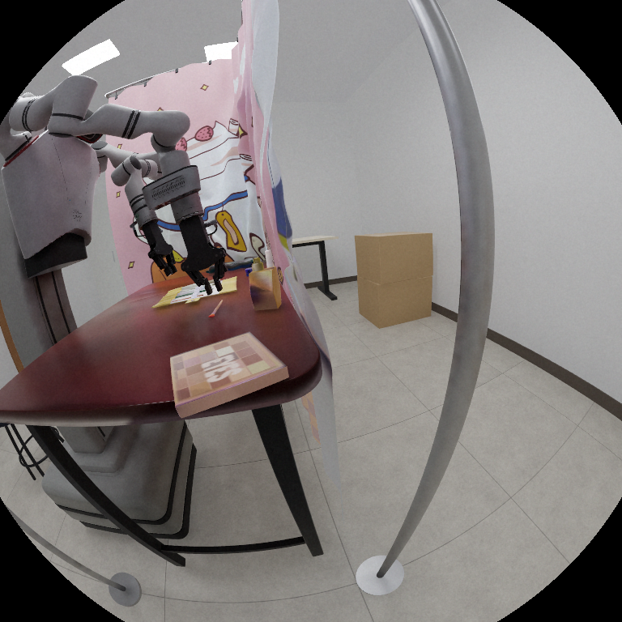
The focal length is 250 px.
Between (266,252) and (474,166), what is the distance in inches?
20.50

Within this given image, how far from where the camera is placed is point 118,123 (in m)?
0.243

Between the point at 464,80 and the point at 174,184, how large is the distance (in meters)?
0.365

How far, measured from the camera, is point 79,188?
387 millimetres

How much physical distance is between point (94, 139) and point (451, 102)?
0.823 metres

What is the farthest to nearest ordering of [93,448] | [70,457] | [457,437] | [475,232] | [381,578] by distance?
[93,448], [381,578], [70,457], [457,437], [475,232]

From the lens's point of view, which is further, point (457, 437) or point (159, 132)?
point (159, 132)

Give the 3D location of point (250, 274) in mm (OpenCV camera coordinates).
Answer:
(-101, -62, 407)

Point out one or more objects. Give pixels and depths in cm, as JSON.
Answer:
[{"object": "gold perfume bottle", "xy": [265, 287], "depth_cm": 40.5}, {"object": "eyeshadow palette", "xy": [215, 381], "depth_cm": 20.2}]

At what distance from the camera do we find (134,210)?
19.32 inches

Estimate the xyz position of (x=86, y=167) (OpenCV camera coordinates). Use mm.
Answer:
(-608, -389, 397)

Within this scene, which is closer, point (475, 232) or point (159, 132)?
point (475, 232)

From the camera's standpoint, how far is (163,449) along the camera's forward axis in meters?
0.626

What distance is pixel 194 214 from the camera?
15.15 inches

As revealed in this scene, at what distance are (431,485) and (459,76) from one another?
13.14 inches

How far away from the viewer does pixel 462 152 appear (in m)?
0.102

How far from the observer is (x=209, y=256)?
0.423m

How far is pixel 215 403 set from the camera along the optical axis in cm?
18.9
